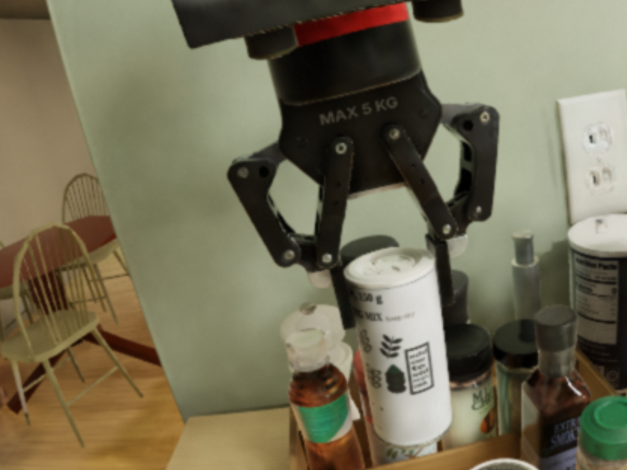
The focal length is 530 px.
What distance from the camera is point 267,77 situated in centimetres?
44.7

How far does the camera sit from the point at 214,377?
0.548m

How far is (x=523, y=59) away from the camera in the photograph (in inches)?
16.81

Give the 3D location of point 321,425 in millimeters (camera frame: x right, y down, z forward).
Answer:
(8, 136, 366)

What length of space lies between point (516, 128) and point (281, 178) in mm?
217

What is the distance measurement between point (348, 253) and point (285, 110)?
18.2 cm

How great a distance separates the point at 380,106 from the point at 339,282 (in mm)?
92

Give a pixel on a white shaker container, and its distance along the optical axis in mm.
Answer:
[404, 342], 273 mm

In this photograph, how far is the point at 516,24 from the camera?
41.7cm

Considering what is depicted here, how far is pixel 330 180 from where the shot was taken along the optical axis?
0.252 m

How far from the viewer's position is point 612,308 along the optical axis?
0.392 metres

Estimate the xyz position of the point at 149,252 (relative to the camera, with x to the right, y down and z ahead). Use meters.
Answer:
(-0.161, 0.017, 0.509)

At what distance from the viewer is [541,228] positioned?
0.475m

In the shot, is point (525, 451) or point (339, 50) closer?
point (339, 50)

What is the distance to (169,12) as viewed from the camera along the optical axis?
1.413 feet

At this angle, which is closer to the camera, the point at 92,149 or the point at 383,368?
the point at 383,368

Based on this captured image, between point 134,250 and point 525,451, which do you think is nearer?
point 525,451

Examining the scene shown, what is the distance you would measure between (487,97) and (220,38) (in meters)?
0.341
